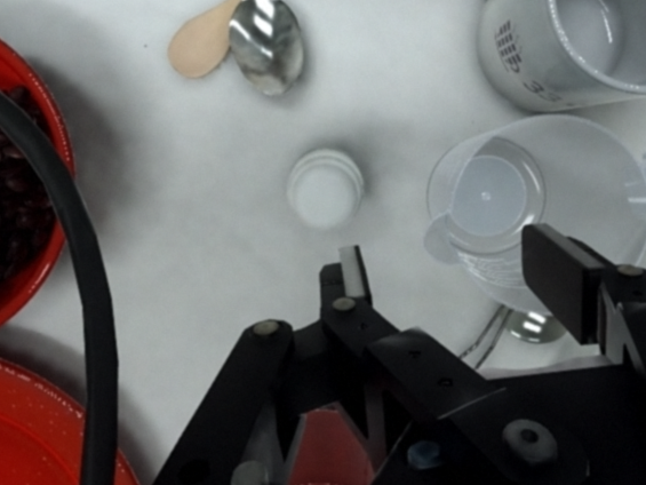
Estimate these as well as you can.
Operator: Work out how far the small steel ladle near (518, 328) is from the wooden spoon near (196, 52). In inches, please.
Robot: 9.6 inches.
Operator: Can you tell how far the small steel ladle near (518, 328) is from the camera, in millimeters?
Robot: 300 millimeters.
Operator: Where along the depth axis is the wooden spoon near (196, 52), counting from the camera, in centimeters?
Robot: 27.1 centimeters.
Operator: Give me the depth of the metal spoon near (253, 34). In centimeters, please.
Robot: 26.8 centimeters.
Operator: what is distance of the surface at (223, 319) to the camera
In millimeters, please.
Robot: 302 millimeters.
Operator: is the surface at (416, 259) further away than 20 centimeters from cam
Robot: Yes.
